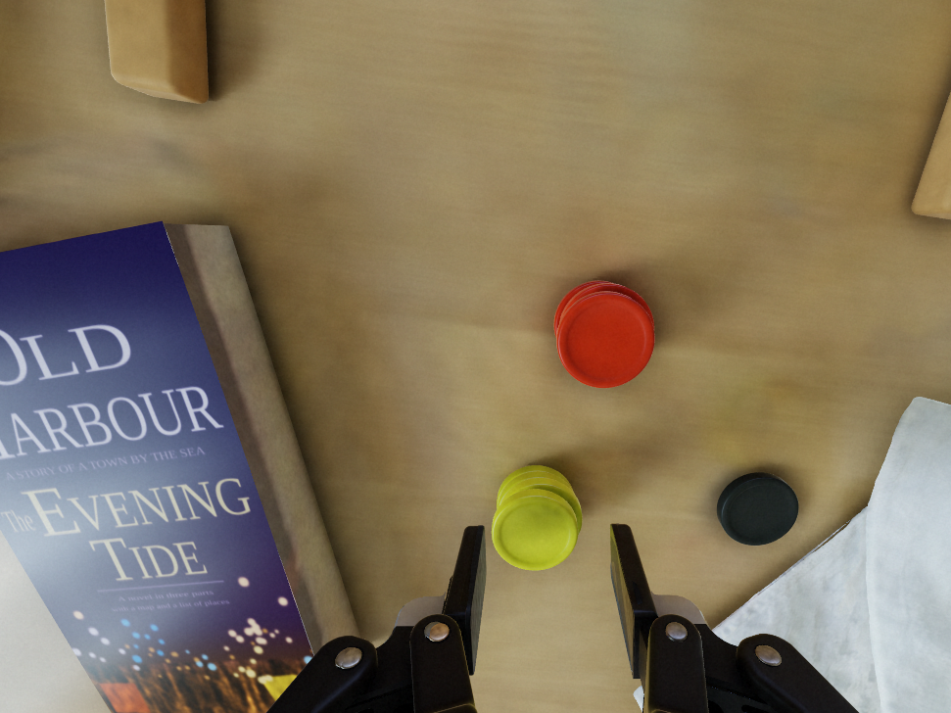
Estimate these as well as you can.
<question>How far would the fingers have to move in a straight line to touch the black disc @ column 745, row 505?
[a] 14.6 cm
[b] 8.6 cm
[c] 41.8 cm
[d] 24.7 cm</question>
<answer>b</answer>
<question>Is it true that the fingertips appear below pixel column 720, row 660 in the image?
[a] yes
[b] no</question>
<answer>b</answer>
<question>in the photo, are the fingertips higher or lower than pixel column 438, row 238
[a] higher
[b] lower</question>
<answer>b</answer>
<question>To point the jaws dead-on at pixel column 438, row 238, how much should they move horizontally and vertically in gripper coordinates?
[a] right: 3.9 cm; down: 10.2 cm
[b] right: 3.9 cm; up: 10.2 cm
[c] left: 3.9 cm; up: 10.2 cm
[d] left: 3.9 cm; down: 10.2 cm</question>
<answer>c</answer>
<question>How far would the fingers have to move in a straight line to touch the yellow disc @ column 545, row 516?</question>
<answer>1.1 cm</answer>
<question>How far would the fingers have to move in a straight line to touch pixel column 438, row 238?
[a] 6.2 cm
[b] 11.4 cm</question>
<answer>b</answer>
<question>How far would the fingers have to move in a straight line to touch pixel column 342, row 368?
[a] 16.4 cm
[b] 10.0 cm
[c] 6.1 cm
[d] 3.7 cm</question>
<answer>b</answer>
